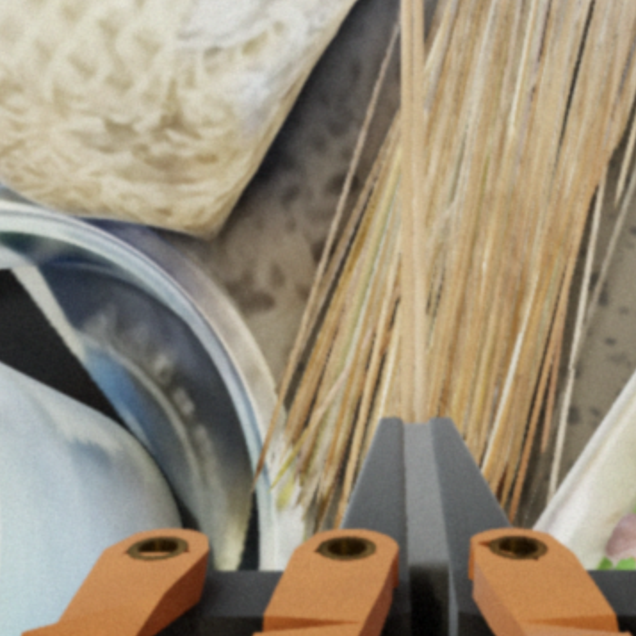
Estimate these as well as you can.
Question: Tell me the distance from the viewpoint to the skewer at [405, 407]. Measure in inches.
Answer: 6.6 inches.

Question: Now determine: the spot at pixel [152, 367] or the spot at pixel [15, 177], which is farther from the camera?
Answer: The more distant is the spot at pixel [152, 367].

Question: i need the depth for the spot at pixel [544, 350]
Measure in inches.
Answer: Close to 14.2 inches.

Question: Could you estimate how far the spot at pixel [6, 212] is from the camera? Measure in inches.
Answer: Roughly 18.8 inches from the viewpoint.

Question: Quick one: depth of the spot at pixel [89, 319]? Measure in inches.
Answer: 19.7 inches from the camera.

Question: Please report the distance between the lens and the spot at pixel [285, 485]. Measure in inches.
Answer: Depth: 15.0 inches.

